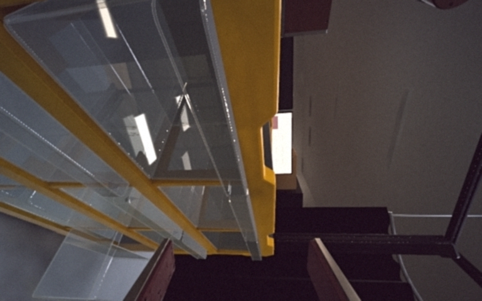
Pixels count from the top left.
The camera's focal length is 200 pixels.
Is it the spot at (85, 143) or the spot at (39, 248) that's closer to the gripper fingers?
Answer:
In the comparison of the spot at (85, 143) and the spot at (39, 248), the gripper's nearest is the spot at (85, 143).
Please give the horizontal and the vertical move that line up the jaws with the spot at (20, 267).
Answer:
Pointing the fingers straight at the spot at (20, 267) calls for a shift of 27.4 centimetres left and 10.3 centimetres down.
From the fingertips, how far forward (along the gripper axis) is the spot at (20, 267)?
Answer:
The forward offset of the spot at (20, 267) from the gripper's fingertips along the gripper's pointing direction is 9.9 centimetres.
